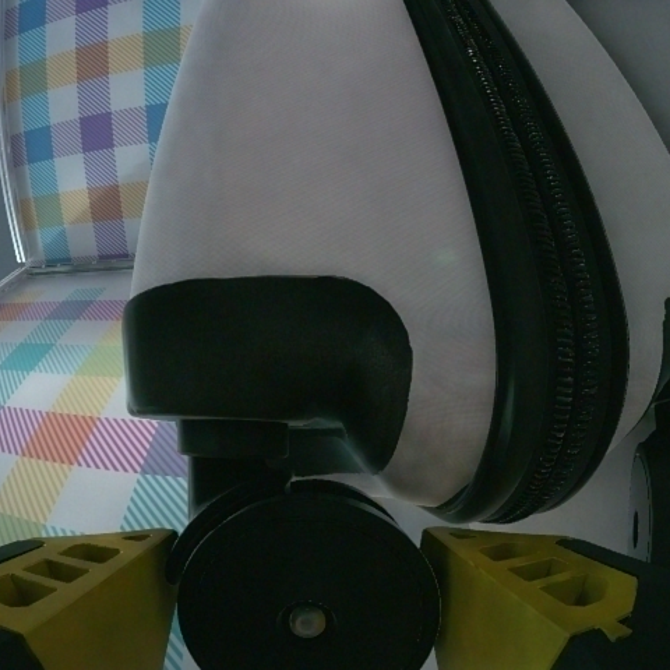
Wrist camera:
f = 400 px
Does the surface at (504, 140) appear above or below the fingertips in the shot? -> Above.
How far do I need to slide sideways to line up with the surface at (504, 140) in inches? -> Right: 2.0 inches.
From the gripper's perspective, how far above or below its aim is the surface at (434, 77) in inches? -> Up: 4.9 inches.
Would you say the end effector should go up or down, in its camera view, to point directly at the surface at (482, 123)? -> Up.
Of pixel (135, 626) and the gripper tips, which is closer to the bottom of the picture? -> Pixel (135, 626).
